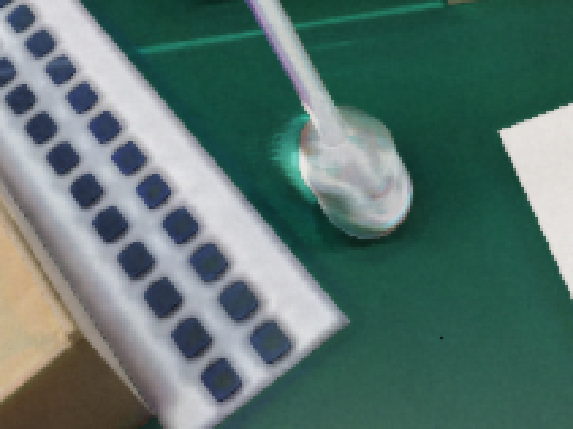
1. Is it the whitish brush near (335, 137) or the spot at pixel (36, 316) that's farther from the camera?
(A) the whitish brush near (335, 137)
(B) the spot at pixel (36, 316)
B
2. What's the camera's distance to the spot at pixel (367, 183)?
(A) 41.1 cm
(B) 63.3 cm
A
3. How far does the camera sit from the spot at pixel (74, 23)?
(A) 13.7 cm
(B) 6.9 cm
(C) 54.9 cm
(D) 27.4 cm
C
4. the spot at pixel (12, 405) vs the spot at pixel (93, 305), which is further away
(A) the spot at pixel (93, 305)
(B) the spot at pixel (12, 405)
A
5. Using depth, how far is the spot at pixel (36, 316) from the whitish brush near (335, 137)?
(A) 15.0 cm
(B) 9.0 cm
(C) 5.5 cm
A
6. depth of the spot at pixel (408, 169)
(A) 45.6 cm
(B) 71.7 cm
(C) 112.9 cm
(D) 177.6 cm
A
